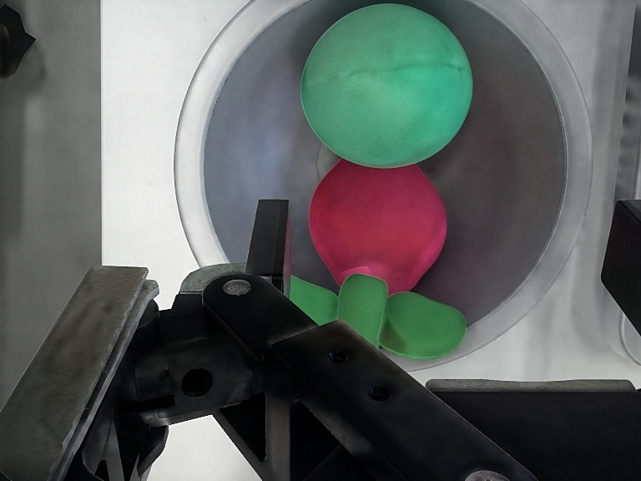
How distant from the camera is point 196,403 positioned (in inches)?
4.64

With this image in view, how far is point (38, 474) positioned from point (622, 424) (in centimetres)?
7.2

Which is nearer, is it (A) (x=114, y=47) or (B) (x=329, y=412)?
(B) (x=329, y=412)

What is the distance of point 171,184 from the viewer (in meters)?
0.27

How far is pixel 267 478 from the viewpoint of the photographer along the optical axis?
0.11 metres

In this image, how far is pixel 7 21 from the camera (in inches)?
25.49

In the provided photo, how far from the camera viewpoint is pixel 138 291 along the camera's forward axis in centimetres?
11.0

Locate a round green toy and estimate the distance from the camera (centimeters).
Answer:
(414, 68), 25.7 centimeters

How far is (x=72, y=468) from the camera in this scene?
0.08 m

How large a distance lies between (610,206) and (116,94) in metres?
0.20

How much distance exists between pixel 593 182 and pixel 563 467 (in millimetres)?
218

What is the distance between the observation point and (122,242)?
0.28m

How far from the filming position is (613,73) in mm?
276

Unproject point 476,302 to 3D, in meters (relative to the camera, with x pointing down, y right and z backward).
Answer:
(0.026, 0.067, -0.301)

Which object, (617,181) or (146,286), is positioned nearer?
(146,286)

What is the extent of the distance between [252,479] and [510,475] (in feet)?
0.78

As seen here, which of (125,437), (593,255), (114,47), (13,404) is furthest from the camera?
(593,255)

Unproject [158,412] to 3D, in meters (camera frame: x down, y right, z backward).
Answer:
(0.028, -0.027, -0.116)
